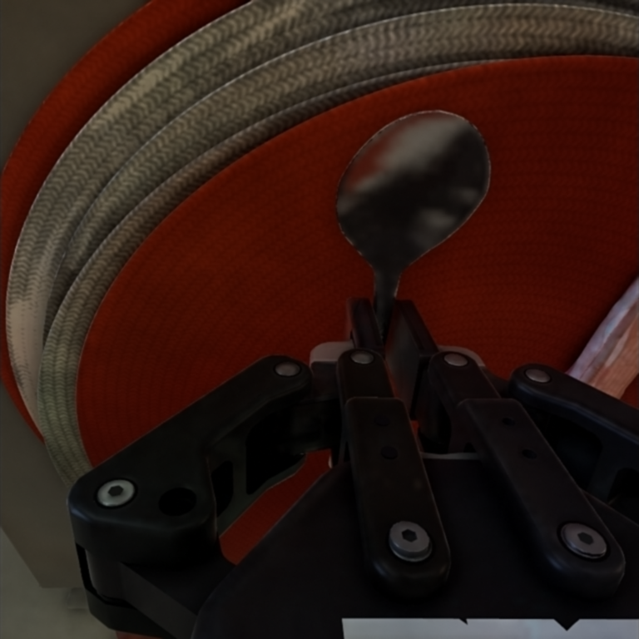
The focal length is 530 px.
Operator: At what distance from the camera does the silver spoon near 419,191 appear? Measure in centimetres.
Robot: The camera is 13.9 cm from the silver spoon near 419,191.
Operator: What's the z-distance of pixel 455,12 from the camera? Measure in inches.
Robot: Its depth is about 5.9 in.
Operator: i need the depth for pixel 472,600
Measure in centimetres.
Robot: 7.3 cm, roughly.
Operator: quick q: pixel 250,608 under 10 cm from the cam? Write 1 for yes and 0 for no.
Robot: 1
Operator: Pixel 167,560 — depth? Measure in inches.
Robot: Around 3.2 in.
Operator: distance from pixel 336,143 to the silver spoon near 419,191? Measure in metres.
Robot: About 0.040 m apart.
